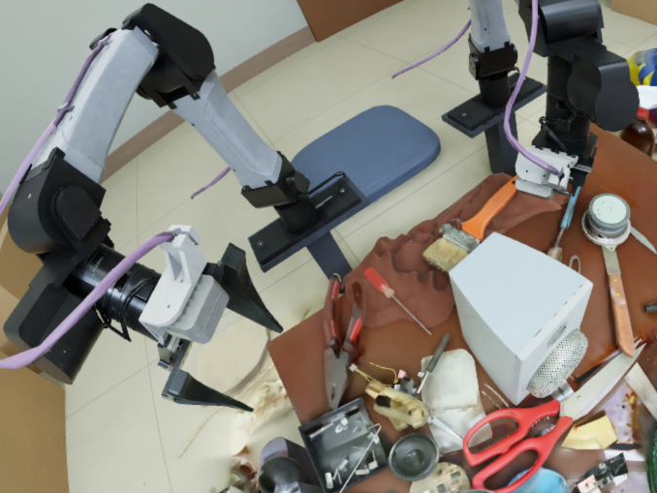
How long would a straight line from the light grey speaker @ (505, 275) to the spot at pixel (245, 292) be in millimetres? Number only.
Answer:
241
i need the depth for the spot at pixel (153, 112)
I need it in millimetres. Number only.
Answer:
1842
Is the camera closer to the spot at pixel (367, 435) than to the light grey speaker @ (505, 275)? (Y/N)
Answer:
N.
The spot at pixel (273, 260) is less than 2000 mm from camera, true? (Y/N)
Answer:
Y.
